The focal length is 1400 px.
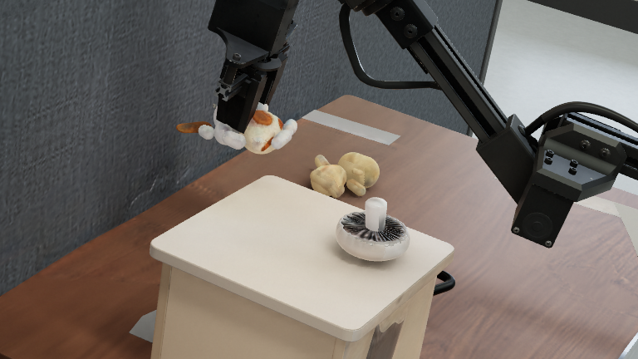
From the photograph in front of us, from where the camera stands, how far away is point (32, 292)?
3.291 feet

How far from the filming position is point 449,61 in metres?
0.904

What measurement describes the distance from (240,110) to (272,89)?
0.102ft

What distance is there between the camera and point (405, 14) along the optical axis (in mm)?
895

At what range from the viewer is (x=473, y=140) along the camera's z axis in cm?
138.6

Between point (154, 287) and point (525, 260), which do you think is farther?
point (525, 260)

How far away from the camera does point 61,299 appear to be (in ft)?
3.285

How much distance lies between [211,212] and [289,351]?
12.4cm

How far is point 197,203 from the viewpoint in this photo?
46.04 inches

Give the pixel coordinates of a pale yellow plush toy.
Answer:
[336,178]

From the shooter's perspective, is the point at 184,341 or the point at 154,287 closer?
the point at 184,341

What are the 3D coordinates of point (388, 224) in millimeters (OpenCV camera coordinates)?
(45, 29, 912)

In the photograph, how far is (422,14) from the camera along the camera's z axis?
895 millimetres

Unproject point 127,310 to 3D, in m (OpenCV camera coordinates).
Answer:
(-0.137, 0.094, 1.002)

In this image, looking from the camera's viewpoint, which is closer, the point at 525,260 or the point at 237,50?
the point at 237,50

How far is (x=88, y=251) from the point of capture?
1.069 m

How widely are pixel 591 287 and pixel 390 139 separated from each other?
289 mm

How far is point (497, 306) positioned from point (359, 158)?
0.212 metres
